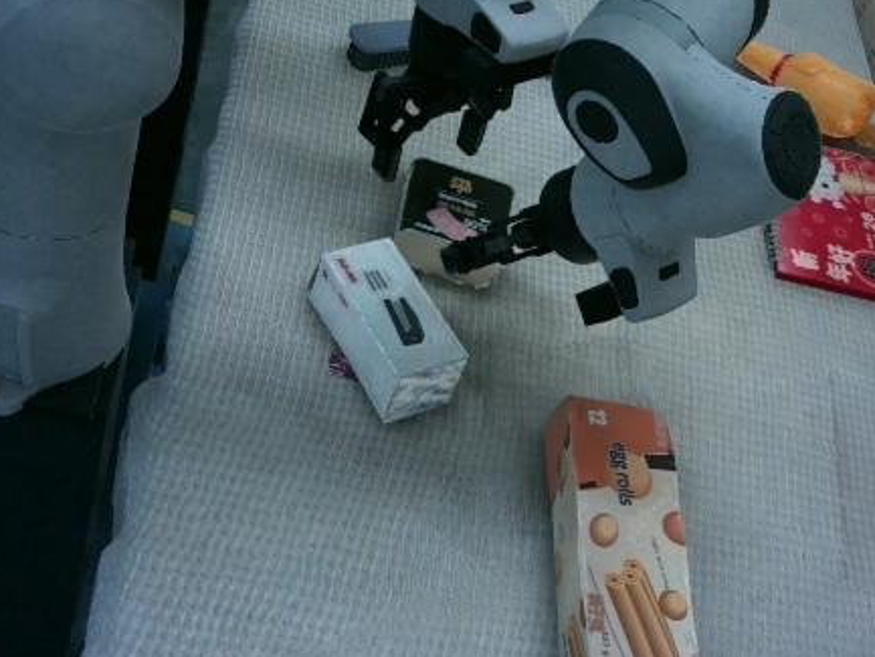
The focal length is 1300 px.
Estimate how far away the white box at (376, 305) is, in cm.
101.0
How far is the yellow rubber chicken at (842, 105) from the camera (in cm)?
136.0
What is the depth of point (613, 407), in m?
1.016
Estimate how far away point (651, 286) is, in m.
0.931
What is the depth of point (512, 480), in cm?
100.5
